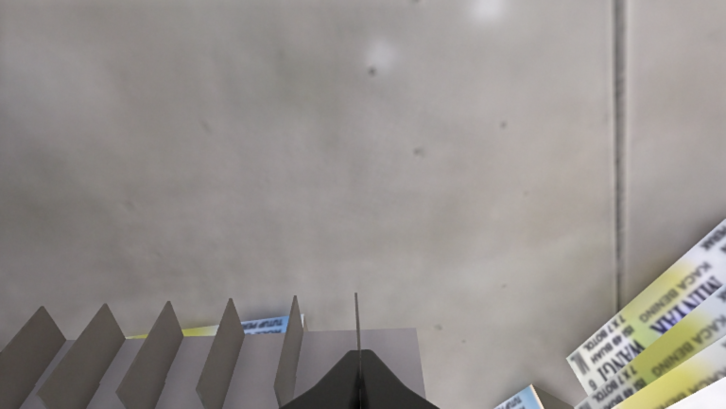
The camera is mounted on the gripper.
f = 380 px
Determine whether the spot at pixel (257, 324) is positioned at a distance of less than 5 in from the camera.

no

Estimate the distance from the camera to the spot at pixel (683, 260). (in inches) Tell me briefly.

That's 8 in.

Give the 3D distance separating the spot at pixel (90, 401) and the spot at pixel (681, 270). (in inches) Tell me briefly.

Roughly 11 in.

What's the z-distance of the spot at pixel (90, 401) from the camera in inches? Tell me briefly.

Close to 4 in.

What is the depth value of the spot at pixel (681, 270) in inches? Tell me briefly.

The camera is 8 in from the spot at pixel (681, 270).

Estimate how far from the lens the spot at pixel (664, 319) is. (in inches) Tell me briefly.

It's 8 in away.

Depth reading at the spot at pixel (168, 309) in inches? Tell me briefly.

It's 5 in away.

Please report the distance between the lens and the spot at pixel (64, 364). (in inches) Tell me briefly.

Looks like 4 in.

